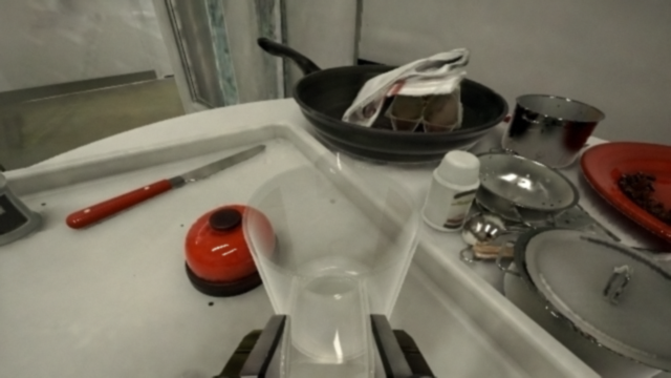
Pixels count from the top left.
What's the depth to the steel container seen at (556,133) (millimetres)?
It's roughly 334 mm from the lens.
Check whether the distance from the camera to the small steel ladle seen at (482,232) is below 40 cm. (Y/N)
Y
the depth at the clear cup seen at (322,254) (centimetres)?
19.9 cm or so.
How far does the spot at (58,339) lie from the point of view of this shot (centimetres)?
Maybe 17.4 cm.
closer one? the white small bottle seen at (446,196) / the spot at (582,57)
Going with the white small bottle seen at (446,196).
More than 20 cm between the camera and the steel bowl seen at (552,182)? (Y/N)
Y
